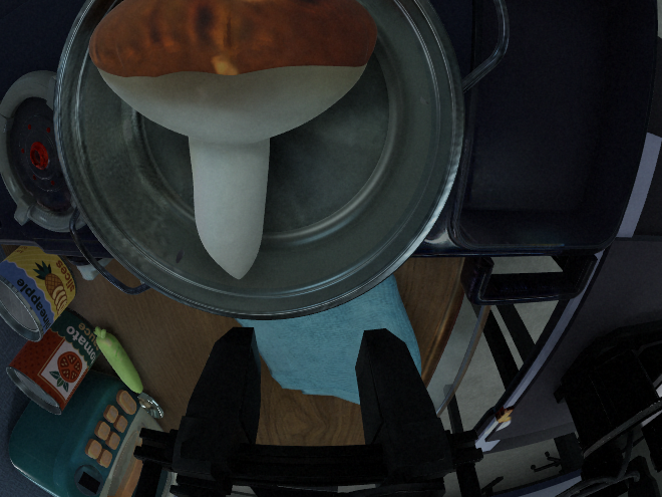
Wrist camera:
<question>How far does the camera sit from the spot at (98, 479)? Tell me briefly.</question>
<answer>About 0.198 m.</answer>
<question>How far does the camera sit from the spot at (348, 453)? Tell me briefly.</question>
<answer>About 0.077 m.</answer>
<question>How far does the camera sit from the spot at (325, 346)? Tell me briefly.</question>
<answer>About 0.216 m.</answer>
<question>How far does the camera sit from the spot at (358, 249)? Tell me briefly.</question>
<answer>About 0.088 m.</answer>
